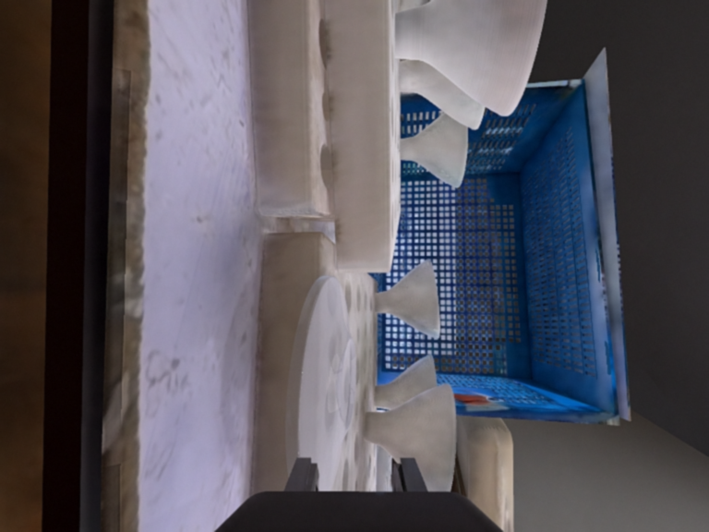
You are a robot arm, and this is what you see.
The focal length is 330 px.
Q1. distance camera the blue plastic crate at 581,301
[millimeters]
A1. 628

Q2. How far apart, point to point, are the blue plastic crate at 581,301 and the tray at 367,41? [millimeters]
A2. 638

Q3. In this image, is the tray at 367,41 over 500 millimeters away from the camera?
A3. No.

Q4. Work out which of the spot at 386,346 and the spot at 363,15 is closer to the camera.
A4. spot at 363,15

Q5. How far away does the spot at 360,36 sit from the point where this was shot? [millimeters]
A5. 186

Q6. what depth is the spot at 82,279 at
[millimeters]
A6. 115

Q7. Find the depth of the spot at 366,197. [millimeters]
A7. 208

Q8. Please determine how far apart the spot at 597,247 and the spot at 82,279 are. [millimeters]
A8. 682

